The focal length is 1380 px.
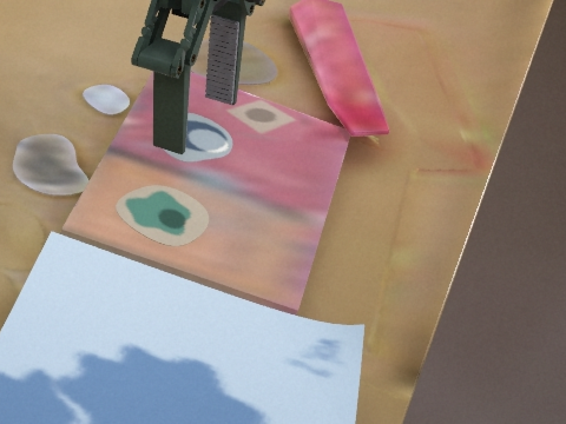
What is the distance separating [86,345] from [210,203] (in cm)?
19.4

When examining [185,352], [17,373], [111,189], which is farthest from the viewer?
[111,189]

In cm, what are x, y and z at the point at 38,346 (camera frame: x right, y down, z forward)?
(-13.9, 7.7, 78.5)

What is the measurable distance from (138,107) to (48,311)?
254mm

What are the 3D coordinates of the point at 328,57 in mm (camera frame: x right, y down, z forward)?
(38, -129, 1146)

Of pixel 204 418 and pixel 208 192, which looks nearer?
pixel 204 418

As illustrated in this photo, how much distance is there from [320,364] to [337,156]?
252mm

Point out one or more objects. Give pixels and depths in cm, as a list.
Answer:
- teal cream sticker (160, 210): 93.6 cm
- grey sticker (57, 176): 96.3 cm

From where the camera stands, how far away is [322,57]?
1.145m

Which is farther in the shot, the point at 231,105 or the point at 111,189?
the point at 231,105

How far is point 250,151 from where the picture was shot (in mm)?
1023

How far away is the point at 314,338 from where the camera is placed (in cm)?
85.6

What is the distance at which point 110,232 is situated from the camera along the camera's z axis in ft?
2.967

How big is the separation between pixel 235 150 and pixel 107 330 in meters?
0.246

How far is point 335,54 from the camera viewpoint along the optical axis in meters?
1.152

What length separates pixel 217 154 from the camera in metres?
1.005

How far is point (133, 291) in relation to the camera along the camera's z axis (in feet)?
2.769

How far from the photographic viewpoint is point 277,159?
3.364ft
